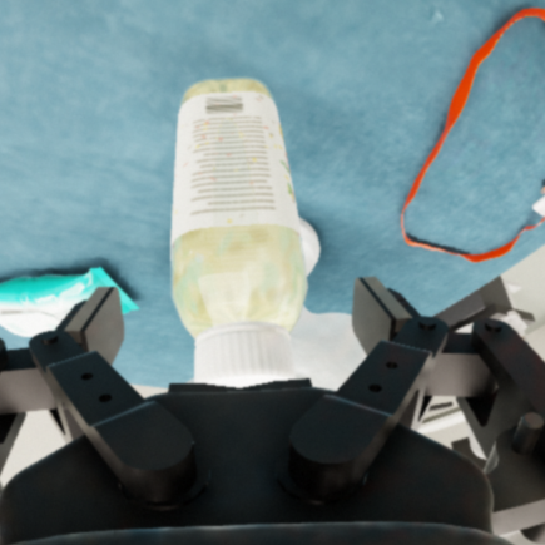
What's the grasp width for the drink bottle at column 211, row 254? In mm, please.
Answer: 55 millimeters
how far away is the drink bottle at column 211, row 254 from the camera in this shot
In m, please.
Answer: 0.161 meters
